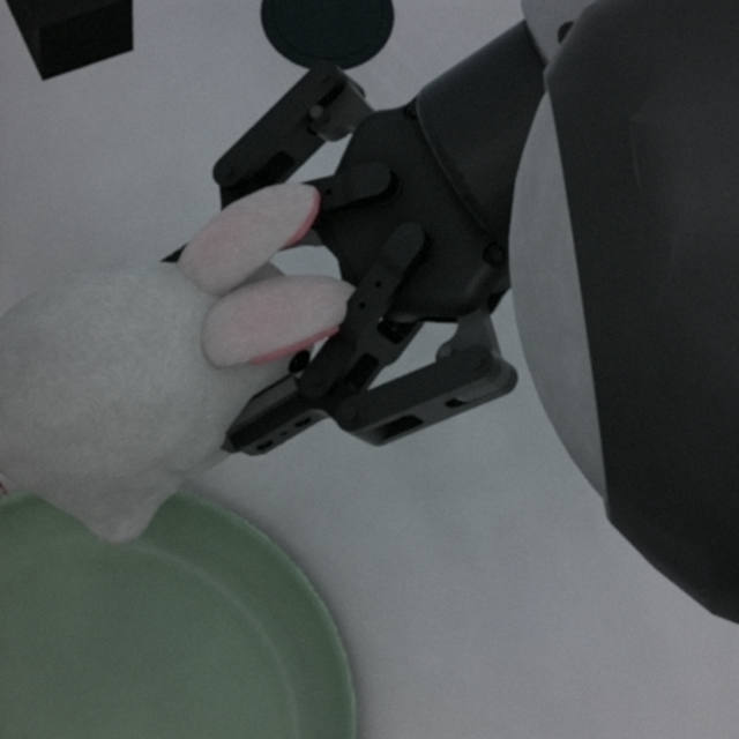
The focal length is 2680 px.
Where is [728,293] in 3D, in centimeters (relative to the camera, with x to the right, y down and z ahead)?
(5.1, -1.1, 37.9)

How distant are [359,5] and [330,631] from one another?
0.308 meters

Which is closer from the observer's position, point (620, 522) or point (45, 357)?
point (620, 522)

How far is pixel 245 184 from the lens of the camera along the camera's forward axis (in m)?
0.949

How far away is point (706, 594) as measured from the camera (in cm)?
40.8

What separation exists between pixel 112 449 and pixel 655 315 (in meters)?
0.531

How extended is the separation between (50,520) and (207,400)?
18.9 cm

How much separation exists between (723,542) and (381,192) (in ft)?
1.733

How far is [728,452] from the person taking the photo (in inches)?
15.14

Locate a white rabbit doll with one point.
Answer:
(200, 338)

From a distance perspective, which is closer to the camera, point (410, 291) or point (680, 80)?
point (680, 80)

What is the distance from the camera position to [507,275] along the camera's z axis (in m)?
0.903

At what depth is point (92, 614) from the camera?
1.065m

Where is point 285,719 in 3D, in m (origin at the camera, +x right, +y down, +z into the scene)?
(-0.033, 0.137, 1.050)

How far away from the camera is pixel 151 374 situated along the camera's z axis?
2.939ft

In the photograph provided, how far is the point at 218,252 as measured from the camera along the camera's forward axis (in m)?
0.910

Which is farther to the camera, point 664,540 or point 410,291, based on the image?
point 410,291

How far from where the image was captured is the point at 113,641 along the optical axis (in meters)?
1.061
